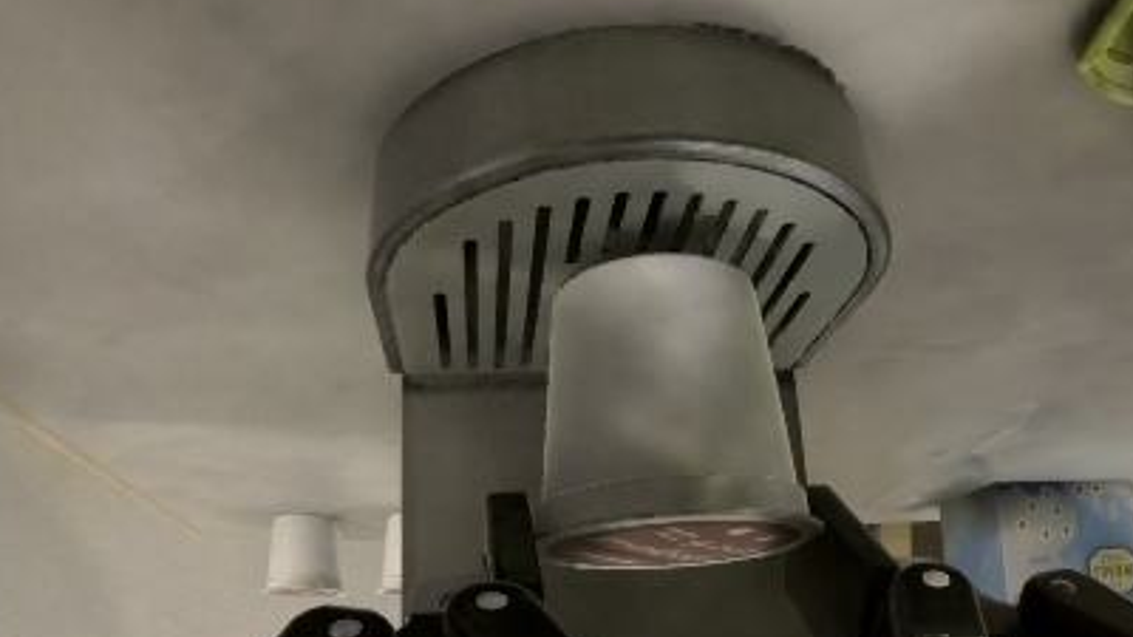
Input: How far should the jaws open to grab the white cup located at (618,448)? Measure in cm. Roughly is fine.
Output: 4
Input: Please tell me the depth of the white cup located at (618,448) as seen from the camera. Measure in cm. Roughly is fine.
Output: 14
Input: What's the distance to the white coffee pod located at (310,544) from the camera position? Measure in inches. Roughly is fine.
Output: 21
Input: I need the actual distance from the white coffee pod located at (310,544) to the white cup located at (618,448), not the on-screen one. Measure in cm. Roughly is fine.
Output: 41
